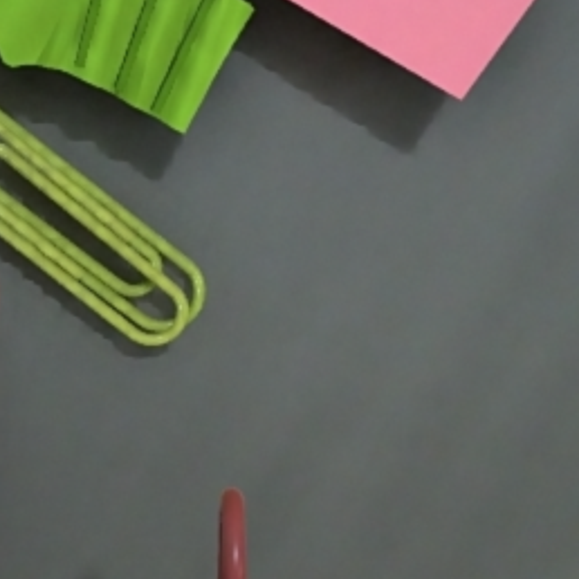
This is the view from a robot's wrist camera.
Work out how far the spot at (205, 443) is from the camera's viewpoint.
Answer:
About 132 millimeters from the camera.
In this picture, how far from the camera is the spot at (274, 521)?
Answer:
137 millimeters from the camera.
Are the camera and the spot at (164, 429) separated by more than 200 millimeters? True or false?
Answer:
false
What distance is the spot at (84, 265) from the camera at?
Answer:
It's roughly 120 millimeters from the lens.
